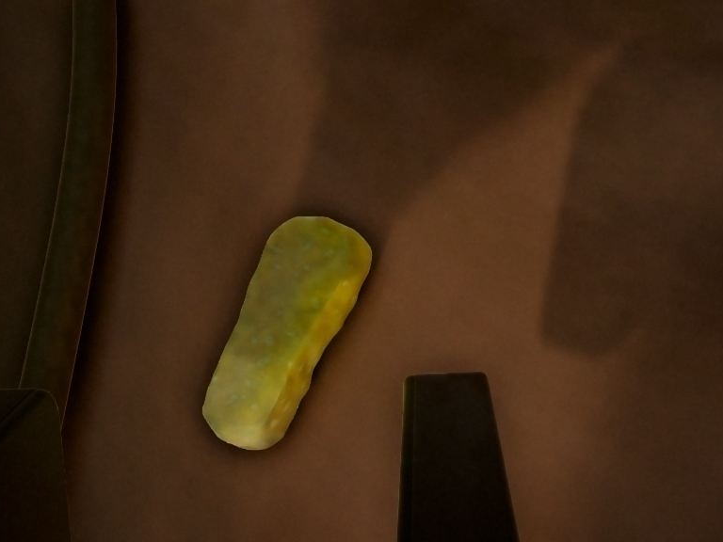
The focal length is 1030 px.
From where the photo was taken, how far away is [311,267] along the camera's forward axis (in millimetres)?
117

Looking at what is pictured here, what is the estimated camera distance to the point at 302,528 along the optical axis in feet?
0.380

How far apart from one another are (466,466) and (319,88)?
0.254 ft

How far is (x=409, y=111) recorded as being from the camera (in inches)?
5.11

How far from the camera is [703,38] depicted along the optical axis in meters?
0.124

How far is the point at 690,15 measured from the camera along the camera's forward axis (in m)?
0.126

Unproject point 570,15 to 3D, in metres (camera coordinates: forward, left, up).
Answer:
(0.129, -0.026, 0.032)

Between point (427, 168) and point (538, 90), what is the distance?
0.055 ft

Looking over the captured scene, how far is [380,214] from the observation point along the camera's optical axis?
126 millimetres

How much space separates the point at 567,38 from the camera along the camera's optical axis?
5.05 inches

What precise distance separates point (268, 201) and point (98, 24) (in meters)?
0.034

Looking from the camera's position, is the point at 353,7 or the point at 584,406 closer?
the point at 584,406

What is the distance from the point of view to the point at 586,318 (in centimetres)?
11.7

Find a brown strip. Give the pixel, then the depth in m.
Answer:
(52, 303), 0.125 m

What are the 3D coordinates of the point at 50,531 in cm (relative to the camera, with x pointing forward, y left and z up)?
(8.3, 2.5, -2.1)

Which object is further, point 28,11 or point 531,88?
point 28,11
